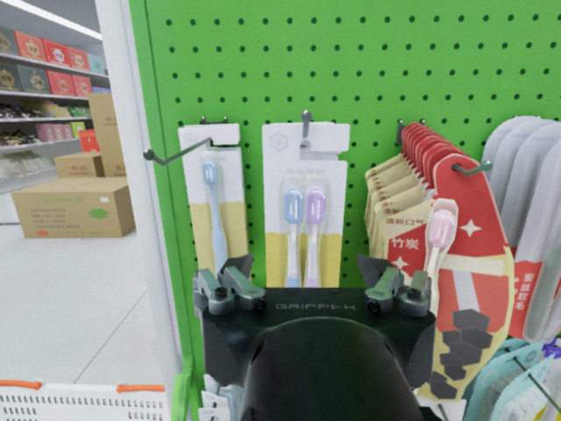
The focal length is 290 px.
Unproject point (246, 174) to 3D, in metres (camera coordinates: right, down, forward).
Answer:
(-0.041, -0.043, 0.350)

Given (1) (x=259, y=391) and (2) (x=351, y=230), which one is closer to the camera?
(1) (x=259, y=391)

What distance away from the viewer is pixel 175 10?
295mm

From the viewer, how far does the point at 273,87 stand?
1.043ft

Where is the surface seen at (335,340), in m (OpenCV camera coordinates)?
(0.015, 0.034, 0.076)

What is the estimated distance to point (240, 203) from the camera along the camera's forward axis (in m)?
0.332

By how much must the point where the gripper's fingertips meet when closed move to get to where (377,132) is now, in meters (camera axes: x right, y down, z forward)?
(0.093, -0.126, 0.100)

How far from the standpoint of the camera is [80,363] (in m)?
0.990

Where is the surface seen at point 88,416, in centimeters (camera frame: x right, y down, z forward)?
(-43.0, 46.2, 64.6)

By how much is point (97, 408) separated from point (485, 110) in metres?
0.901

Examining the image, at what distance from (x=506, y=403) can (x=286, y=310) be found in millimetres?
409

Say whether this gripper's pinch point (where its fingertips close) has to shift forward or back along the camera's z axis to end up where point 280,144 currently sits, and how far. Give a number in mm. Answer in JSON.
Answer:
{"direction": "back", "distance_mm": 23}

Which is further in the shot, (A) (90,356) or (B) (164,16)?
(A) (90,356)

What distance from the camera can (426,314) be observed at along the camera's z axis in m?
0.112

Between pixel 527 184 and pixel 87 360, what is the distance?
1.289 metres

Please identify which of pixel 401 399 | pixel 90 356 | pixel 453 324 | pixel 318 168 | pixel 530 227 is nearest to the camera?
pixel 401 399

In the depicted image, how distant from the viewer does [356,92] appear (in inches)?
12.54

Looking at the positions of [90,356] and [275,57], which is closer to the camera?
[275,57]

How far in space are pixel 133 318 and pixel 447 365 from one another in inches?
49.47

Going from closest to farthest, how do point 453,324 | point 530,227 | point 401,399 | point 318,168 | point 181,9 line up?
point 401,399
point 318,168
point 453,324
point 530,227
point 181,9

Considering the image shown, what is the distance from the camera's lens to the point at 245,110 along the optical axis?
0.326m

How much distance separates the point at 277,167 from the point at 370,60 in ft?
0.613

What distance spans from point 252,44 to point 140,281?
1.465 meters

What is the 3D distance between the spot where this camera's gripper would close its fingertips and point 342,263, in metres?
0.172

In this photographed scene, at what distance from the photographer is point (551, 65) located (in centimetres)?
30.8

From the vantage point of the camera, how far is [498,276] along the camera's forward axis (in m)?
0.218

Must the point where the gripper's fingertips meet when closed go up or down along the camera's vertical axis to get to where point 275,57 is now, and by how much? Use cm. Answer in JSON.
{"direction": "up", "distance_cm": 20.0}
